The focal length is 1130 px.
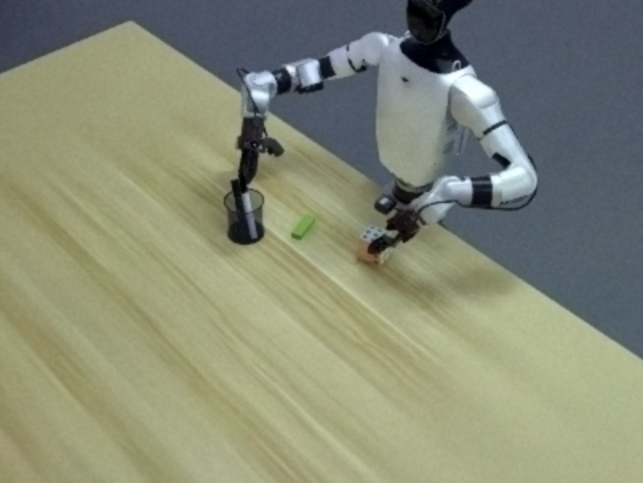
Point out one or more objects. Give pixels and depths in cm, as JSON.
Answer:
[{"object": "black mesh pen holder", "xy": [248, 223], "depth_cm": 243.1}]

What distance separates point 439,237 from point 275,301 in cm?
40.5

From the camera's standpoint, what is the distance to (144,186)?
262.6 centimetres

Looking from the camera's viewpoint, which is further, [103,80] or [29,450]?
[103,80]

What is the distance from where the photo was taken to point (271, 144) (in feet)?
8.040

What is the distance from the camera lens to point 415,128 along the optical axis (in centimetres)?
241.3

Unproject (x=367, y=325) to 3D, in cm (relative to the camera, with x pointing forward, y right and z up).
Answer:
(228.0, 9.2, -16.9)

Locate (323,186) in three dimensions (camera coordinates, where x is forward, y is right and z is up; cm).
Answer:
(262.5, 0.5, 12.7)

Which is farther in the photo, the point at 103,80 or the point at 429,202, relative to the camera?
the point at 103,80

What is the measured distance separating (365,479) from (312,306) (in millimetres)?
448

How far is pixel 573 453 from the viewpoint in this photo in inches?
80.12

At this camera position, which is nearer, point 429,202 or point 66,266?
point 429,202

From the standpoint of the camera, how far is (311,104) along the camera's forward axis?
427.7cm

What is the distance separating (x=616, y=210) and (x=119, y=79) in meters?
1.752

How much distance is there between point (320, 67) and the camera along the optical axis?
2538mm

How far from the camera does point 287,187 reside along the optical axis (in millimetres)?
2620

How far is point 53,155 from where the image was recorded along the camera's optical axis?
271.6 centimetres

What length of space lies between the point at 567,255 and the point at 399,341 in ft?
5.005
